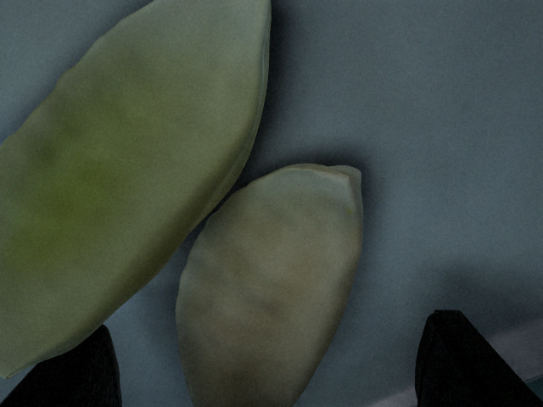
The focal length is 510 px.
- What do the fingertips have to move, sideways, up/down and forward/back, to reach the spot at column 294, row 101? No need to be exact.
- 0 centimetres to the right, then 4 centimetres up, then 2 centimetres forward
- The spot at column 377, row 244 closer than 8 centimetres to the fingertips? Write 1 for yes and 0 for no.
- 1
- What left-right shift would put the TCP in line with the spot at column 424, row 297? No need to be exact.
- 4 centimetres to the right
